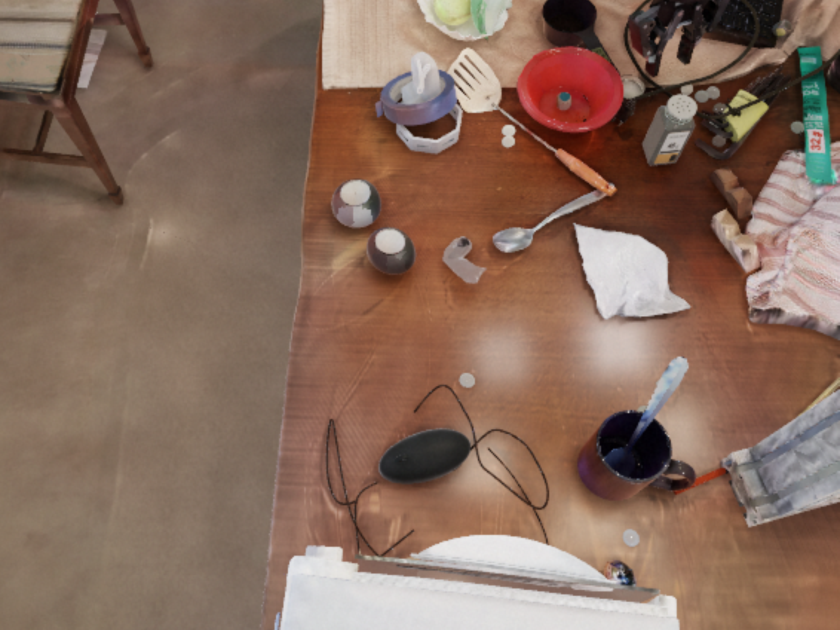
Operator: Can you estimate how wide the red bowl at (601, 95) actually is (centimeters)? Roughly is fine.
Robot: 15
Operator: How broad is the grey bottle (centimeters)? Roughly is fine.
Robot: 5
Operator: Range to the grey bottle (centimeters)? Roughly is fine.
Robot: 110
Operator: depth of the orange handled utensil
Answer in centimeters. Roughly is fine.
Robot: 119
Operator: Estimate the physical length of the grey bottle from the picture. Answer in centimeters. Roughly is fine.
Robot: 11
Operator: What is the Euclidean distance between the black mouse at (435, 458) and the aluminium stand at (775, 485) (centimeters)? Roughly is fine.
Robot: 38
